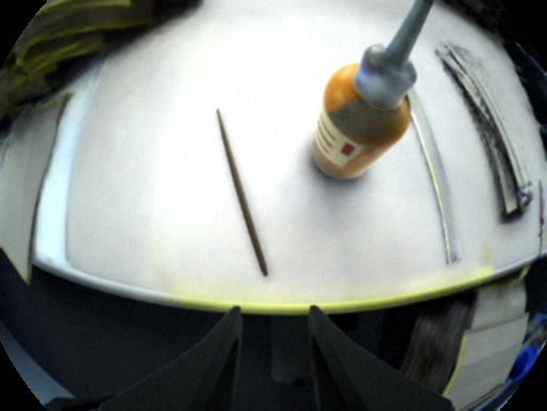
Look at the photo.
the orange glue bottle at <335, 147> along-axis offset from the jaw tips - 8.2 cm.
TCP correction for the long flat strip at <420, 123> - Right by 18.9 cm, up by 11.3 cm.
left or right from the fingertips to the orange glue bottle at <335, 147> - Right.
end effector tip to the surface at <232, 217> distance - 12.9 cm.
the surface at <411, 253> left-right relation to gripper - Right.
